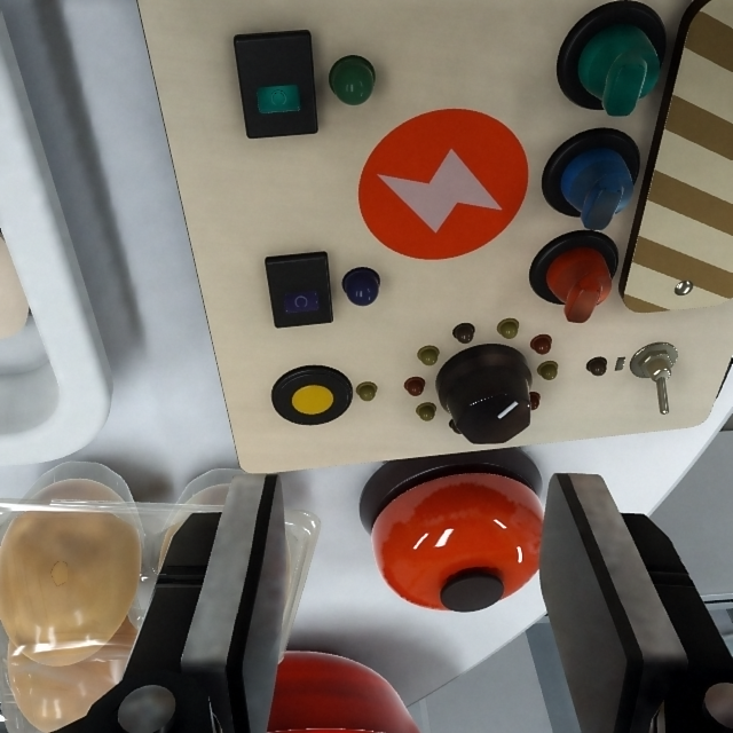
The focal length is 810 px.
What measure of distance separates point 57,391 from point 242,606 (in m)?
0.153

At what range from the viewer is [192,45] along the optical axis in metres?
0.161

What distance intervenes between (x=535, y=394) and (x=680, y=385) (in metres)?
0.046

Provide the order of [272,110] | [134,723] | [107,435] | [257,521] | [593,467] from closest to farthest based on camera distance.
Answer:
[134,723]
[257,521]
[272,110]
[107,435]
[593,467]

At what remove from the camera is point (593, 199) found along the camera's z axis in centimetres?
17.7

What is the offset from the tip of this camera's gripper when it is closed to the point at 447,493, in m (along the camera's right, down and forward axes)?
(0.021, 0.020, 0.158)

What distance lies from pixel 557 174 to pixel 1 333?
0.156m

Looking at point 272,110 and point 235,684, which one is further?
point 272,110

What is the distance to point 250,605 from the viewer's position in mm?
92

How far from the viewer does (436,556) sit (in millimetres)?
280

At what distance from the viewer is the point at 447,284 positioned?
210mm

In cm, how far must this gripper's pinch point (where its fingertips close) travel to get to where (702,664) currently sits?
4.6

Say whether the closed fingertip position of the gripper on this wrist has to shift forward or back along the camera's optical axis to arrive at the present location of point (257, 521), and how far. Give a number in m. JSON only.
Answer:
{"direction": "back", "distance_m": 0.018}

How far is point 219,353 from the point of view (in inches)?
8.55

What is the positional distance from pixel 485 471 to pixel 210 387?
10.3 cm

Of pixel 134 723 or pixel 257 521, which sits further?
pixel 257 521

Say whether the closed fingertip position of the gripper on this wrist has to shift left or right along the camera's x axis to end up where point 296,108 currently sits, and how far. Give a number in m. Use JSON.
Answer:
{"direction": "left", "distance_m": 0.021}

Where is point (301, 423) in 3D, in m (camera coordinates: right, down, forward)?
(-0.019, 0.016, 0.237)

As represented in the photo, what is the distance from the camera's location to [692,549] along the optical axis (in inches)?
50.71

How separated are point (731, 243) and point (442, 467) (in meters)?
0.126

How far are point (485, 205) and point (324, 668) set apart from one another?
0.251 metres

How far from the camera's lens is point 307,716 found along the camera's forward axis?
0.338m

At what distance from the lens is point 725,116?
180mm

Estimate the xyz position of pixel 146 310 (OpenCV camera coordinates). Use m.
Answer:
(-0.065, -0.016, 0.241)

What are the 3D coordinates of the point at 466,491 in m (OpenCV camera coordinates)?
(0.034, 0.043, 0.280)

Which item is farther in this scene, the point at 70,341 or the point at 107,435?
the point at 107,435

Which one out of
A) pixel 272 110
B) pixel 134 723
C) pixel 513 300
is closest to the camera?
pixel 134 723
